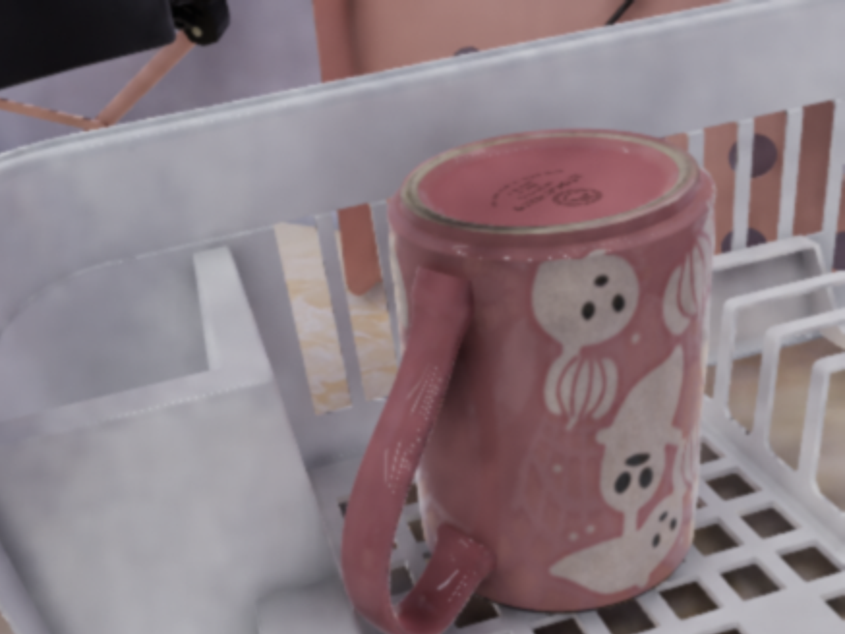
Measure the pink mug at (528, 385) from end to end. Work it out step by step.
Real span ≈ 14.3 cm
Endpoints: (512, 608), (547, 129)
Span in the image = sqrt((547 - 512)^2 + (608 - 129)^2) = 480 px
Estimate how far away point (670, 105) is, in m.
0.322
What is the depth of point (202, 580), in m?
0.243
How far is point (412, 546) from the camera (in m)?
0.299
